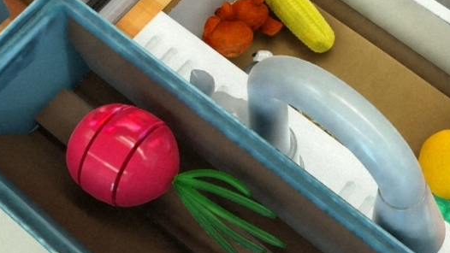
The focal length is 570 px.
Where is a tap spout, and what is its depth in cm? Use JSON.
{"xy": [336, 106], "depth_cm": 21.9}
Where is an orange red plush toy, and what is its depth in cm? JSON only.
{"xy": [219, 37], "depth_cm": 52.8}
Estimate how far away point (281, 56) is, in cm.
24.4
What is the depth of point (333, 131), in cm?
22.4
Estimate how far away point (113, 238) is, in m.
0.29
